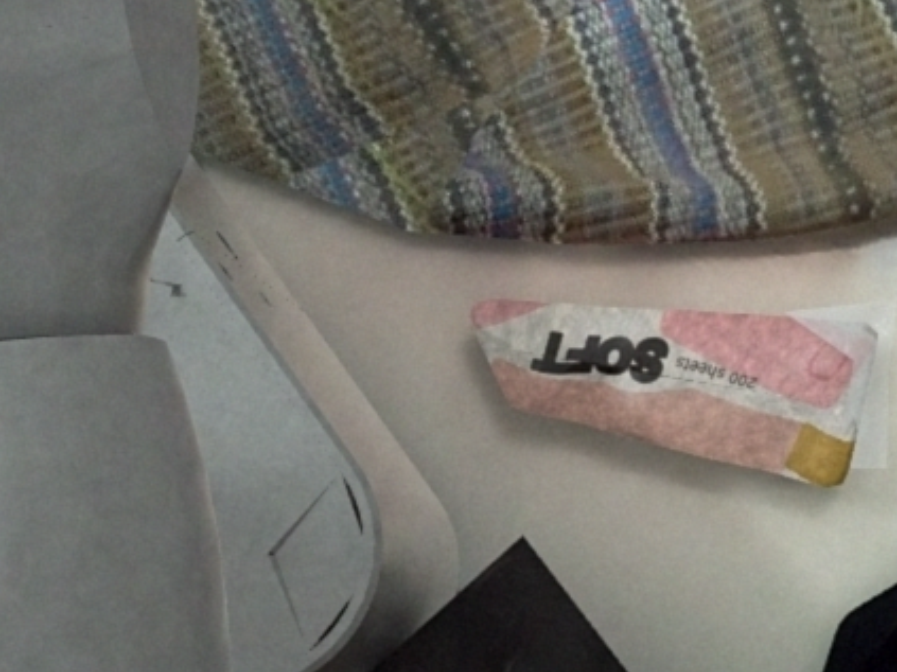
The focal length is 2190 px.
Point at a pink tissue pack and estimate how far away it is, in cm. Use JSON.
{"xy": [760, 416], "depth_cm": 95.6}
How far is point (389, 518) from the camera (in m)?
0.775
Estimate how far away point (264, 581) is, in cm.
75.1
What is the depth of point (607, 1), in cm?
103.3
